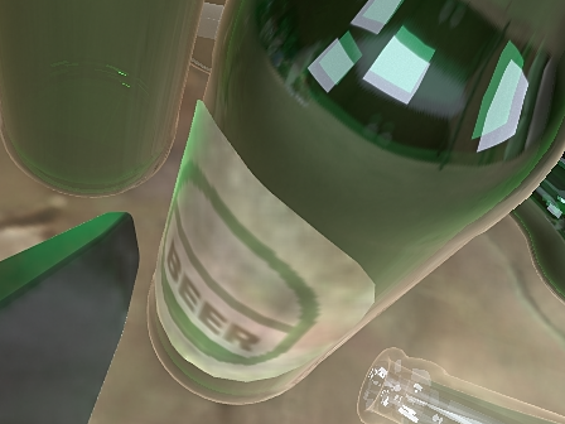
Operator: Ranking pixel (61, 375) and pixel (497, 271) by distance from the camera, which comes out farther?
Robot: The farther one is pixel (497, 271).
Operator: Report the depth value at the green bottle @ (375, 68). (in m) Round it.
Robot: 0.08 m, roughly.
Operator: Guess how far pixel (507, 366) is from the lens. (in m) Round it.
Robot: Roughly 0.26 m from the viewpoint.
